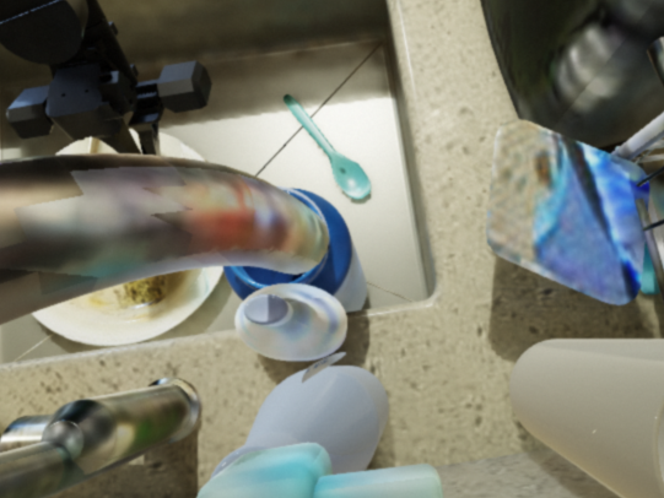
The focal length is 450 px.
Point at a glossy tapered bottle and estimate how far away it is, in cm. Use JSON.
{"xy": [281, 318], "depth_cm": 20.9}
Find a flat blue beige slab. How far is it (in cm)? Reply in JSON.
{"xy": [536, 191], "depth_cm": 33.1}
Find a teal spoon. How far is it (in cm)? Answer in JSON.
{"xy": [349, 172], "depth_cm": 59.2}
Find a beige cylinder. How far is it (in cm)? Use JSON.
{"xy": [598, 399], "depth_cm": 22.7}
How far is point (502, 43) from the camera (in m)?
0.422
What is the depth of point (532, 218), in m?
0.327
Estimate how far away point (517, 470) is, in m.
0.340
